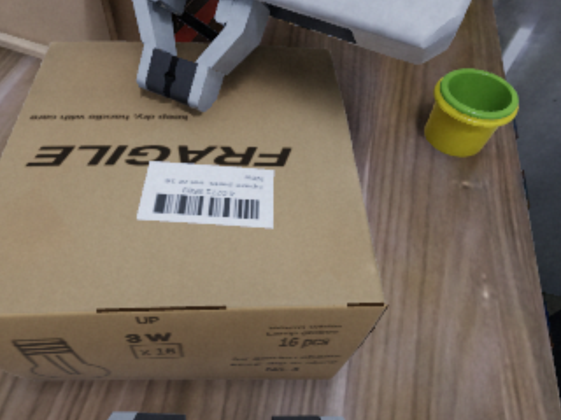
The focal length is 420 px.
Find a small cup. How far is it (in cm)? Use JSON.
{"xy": [491, 91], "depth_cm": 29.4}
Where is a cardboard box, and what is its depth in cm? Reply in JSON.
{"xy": [109, 172], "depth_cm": 16.7}
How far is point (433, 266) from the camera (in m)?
0.252
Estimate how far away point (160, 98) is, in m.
0.193
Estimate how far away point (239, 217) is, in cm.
15.7
